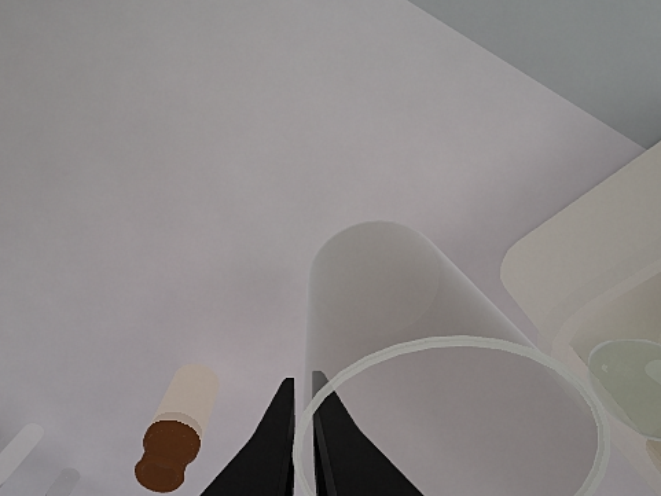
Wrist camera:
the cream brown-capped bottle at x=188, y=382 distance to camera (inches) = 10
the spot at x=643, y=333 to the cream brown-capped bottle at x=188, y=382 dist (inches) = 14
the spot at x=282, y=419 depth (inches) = 3
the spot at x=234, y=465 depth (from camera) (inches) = 2
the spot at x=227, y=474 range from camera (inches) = 2
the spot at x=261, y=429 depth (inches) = 3
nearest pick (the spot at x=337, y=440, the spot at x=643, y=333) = spot at x=337, y=440
